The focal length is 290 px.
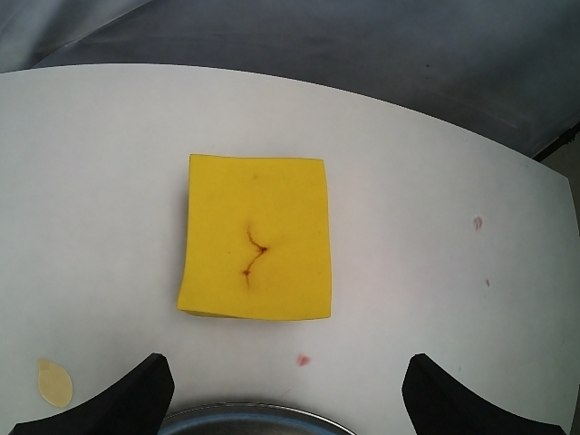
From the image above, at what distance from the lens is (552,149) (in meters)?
0.58

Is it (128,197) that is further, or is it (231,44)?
(231,44)

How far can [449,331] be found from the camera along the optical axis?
0.24m

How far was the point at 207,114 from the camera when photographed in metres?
0.29

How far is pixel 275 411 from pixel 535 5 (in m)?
0.73

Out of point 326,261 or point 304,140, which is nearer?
point 326,261

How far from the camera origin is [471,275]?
10.44 inches

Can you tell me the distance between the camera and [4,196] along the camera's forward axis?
22.8 centimetres

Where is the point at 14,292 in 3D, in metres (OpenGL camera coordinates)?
(-0.296, -0.080, -0.200)

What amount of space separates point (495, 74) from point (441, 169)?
0.42 meters

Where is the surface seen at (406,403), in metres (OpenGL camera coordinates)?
(0.049, -0.078, -0.096)

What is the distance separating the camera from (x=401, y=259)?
0.858 feet

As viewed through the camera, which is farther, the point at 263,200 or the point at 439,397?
the point at 263,200

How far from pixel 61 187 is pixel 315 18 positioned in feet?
1.73

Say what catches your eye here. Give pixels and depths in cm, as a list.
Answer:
- yellow sponge [245, 234]: 19.0 cm

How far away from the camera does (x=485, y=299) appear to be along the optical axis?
0.846ft

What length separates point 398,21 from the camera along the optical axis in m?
0.46

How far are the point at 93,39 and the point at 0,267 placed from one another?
0.61 meters
